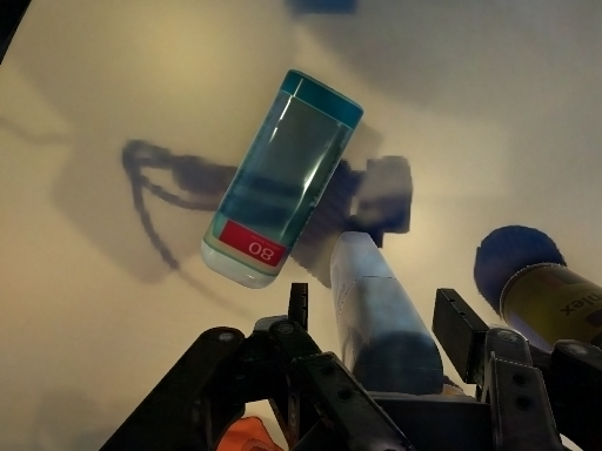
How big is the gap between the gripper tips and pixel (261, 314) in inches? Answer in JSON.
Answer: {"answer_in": 3.7}
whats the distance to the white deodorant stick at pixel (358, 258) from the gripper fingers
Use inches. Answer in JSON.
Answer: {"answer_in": 0.8}
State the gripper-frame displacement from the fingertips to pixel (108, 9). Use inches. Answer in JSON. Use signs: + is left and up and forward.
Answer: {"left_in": 5.3, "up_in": 5.4, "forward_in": 2.5}
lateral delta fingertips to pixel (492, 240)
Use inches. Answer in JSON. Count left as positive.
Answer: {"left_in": -3.3}
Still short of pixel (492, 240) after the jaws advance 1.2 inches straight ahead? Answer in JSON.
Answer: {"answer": true}
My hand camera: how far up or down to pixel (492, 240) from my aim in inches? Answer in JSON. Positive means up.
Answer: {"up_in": 0.4}
